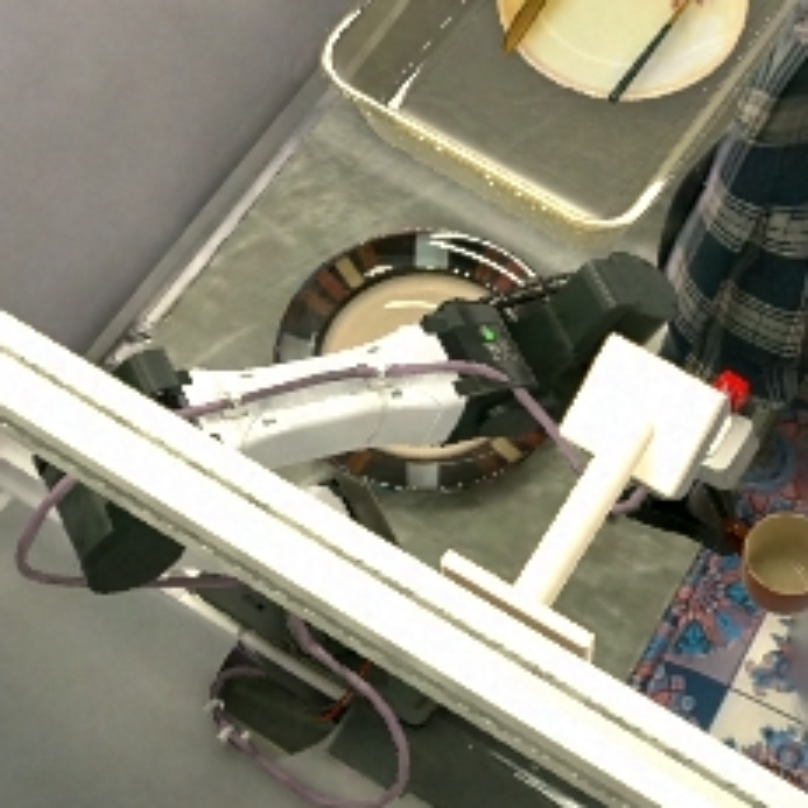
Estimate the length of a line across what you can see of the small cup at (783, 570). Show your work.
Actual size: about 6.8 cm
Edge pixels: (776, 514), (789, 615)
Apparent size = sqrt((789 - 776)^2 + (615 - 514)^2) = 102 px
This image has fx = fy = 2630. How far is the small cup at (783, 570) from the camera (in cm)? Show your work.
Distance from the camera = focal length * actual size / apparent size = 2630 * 6.8 / 102 = 175.3 cm
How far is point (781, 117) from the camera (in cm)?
170.7
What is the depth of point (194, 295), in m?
2.054
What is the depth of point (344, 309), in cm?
203.2
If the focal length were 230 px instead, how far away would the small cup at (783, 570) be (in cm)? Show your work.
Distance from the camera = focal length * actual size / apparent size = 230 * 6.8 / 102 = 15.3 cm
